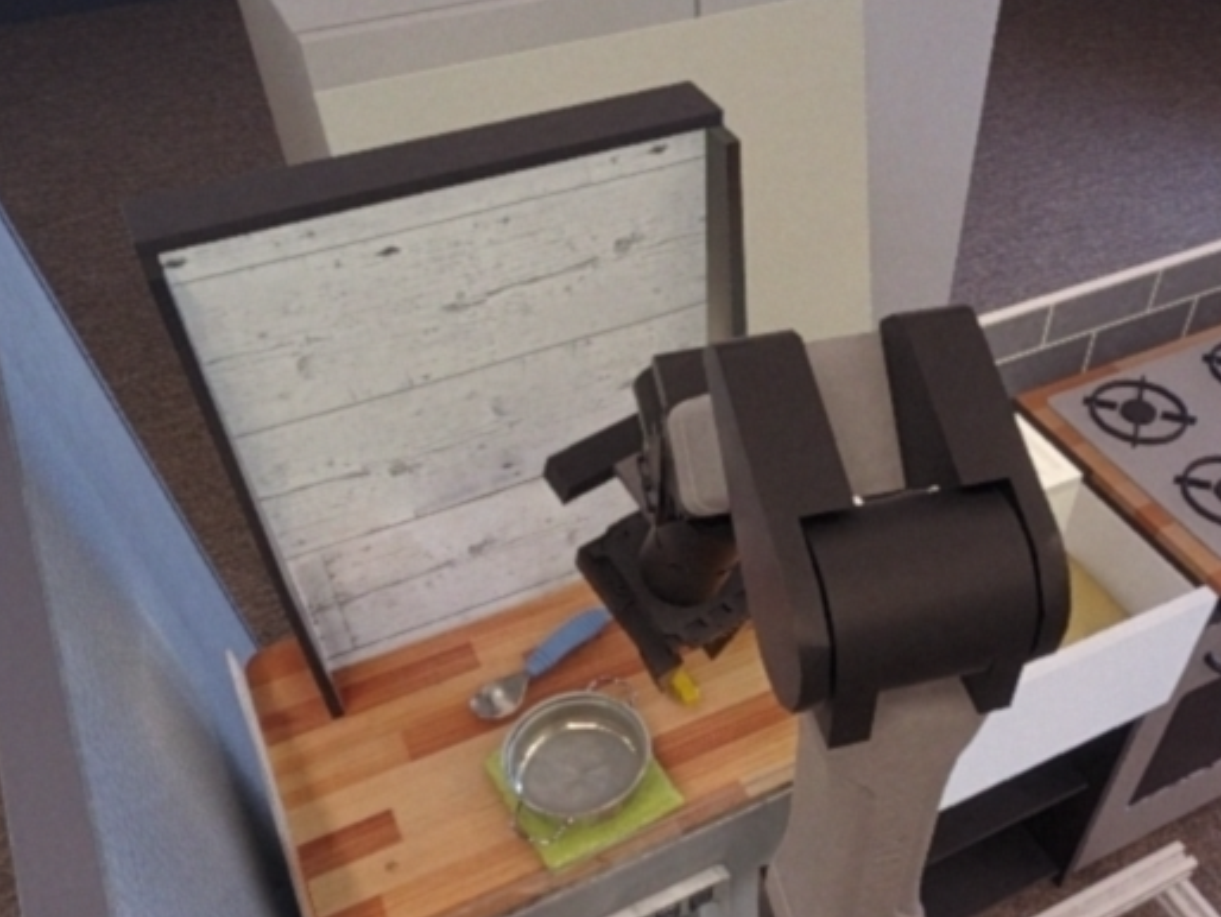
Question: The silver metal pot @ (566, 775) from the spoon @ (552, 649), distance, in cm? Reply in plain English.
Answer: My estimate is 10.9 centimetres.

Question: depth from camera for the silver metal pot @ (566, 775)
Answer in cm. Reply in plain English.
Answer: It's roughly 78.2 centimetres from the lens.

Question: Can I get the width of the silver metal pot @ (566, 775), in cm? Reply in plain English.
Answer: Best guess: 9.9 centimetres.

